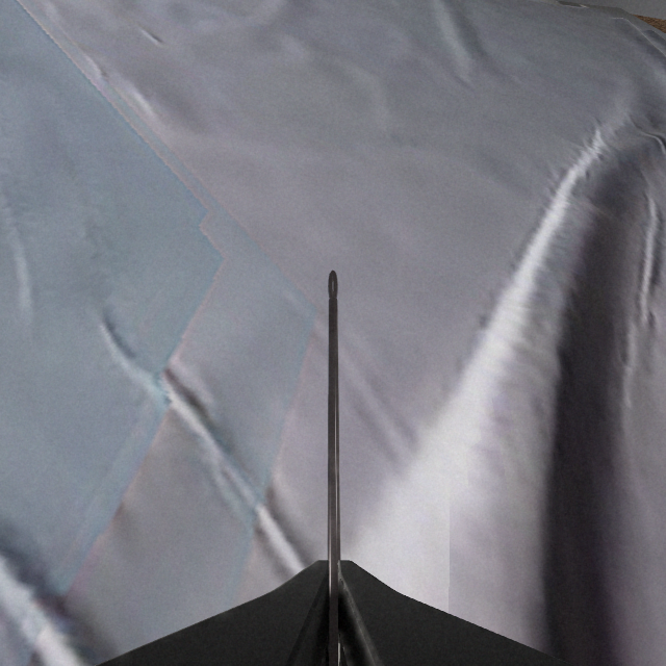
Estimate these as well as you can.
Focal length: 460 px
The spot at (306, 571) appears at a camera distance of 7.9 cm.
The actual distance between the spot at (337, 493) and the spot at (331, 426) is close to 1.7 cm.
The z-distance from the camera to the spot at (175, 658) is 3.8 cm.
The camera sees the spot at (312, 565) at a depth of 8.6 cm.
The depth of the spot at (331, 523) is 10.4 cm.
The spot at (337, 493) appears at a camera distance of 10.9 cm.
